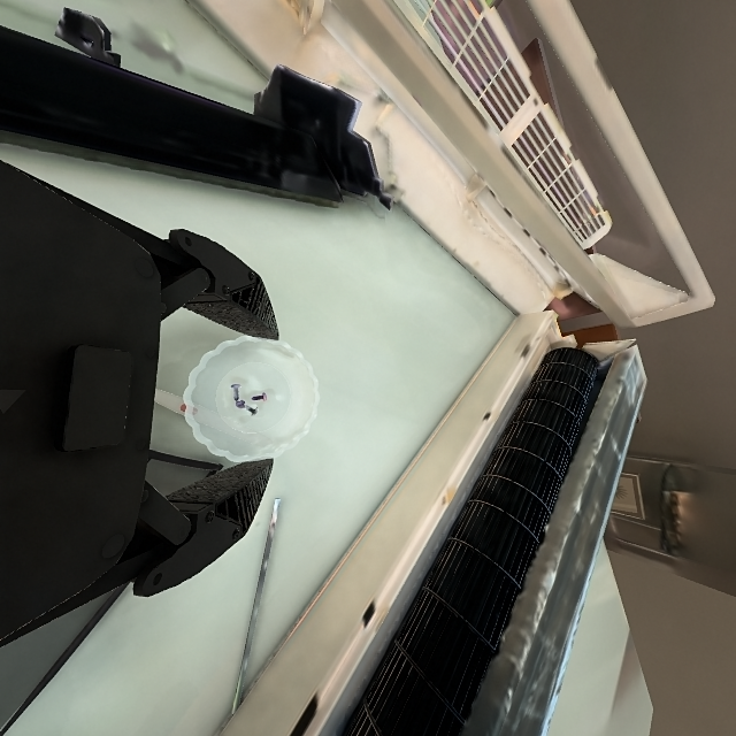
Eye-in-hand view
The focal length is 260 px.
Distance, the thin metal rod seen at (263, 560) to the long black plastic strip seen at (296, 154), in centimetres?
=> 40.5 cm
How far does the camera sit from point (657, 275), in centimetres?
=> 112.7 cm
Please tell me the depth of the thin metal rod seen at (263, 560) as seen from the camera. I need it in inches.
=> 9.4 in
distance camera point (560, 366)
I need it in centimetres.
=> 44.9 cm
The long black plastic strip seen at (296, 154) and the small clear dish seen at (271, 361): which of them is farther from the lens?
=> the long black plastic strip
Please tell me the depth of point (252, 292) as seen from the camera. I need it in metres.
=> 0.139 m
